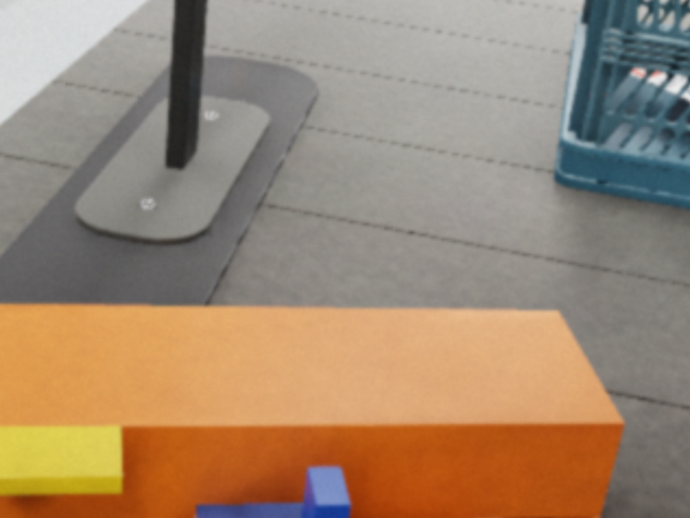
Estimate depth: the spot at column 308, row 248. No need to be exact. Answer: 47 centimetres
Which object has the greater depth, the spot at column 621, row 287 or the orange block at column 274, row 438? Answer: the spot at column 621, row 287
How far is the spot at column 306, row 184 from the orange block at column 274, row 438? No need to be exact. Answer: 23 centimetres
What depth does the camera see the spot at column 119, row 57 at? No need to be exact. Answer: 62 centimetres
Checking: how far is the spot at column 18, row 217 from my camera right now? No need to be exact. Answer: 47 centimetres
